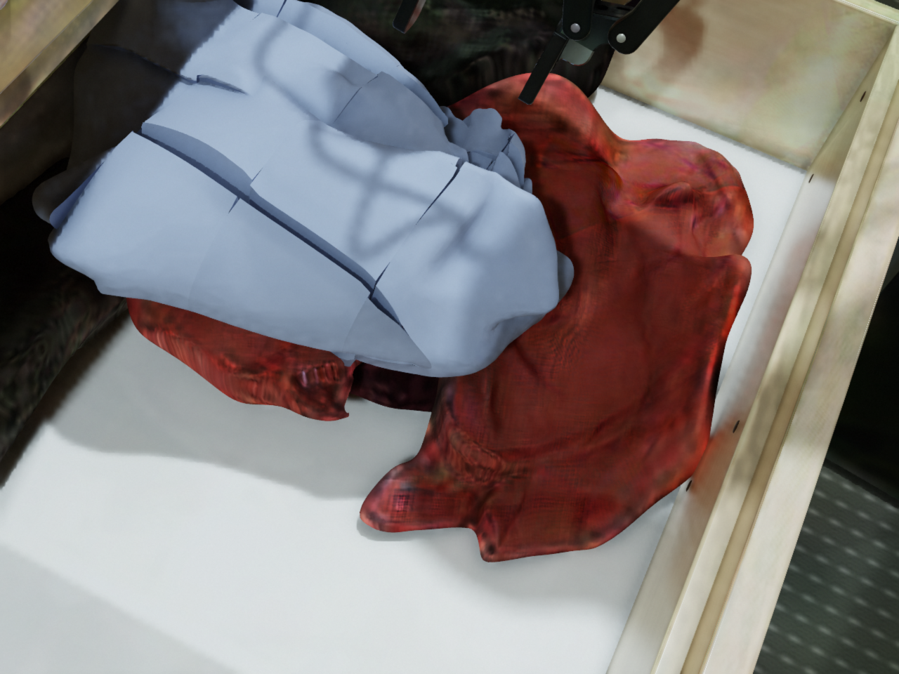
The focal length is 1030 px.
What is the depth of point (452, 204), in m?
0.46
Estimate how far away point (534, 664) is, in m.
0.56
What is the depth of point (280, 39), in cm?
52.0
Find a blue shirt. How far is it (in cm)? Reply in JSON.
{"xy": [274, 218], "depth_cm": 47.6}
